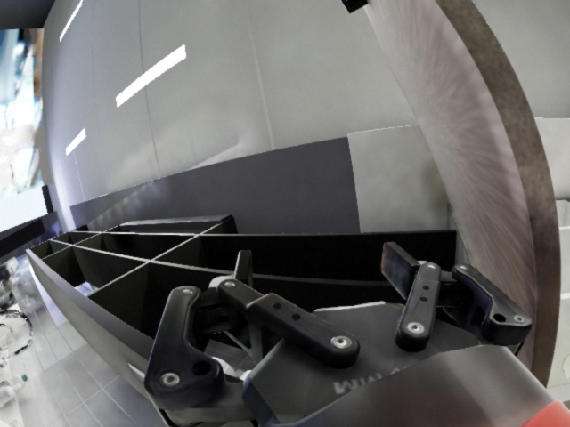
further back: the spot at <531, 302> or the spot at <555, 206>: the spot at <531, 302>
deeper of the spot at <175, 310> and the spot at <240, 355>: the spot at <240, 355>
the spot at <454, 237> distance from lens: 70 cm
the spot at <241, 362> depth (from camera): 79 cm
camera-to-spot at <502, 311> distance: 7 cm
